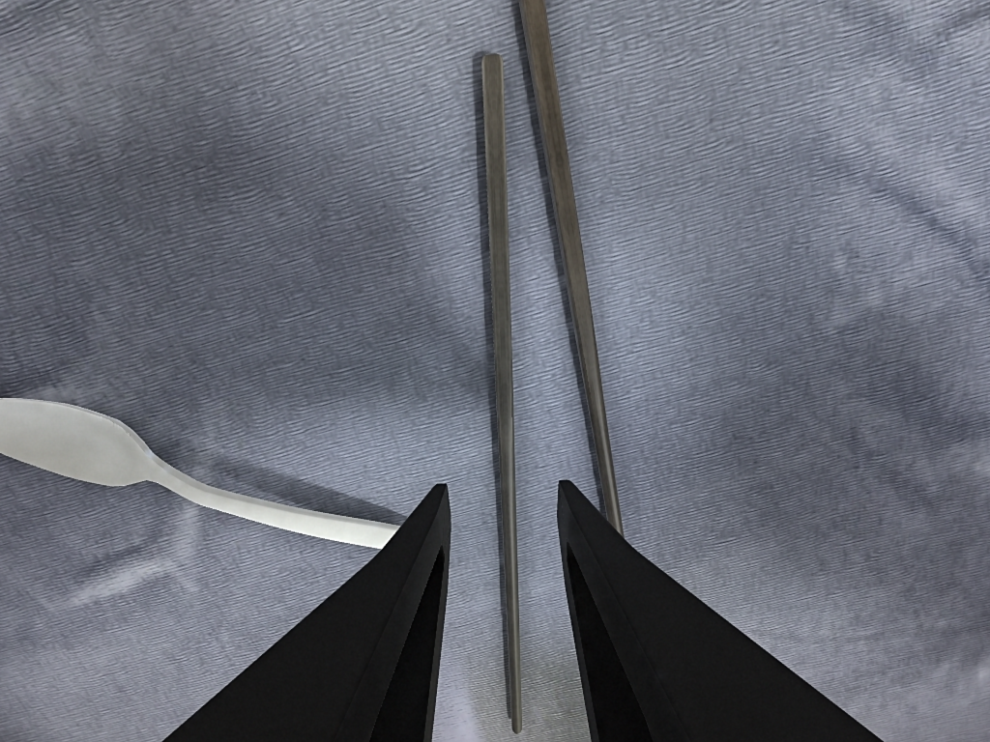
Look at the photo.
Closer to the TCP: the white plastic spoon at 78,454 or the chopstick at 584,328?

chopstick

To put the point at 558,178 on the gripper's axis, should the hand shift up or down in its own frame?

up

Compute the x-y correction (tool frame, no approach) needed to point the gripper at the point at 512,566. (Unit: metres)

0.005 right, then 0.054 down

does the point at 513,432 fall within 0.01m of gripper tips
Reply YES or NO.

NO.

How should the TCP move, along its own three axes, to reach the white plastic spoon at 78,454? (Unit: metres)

0.149 left, then 0.011 down, then 0.033 forward

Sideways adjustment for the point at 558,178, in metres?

0.017 right

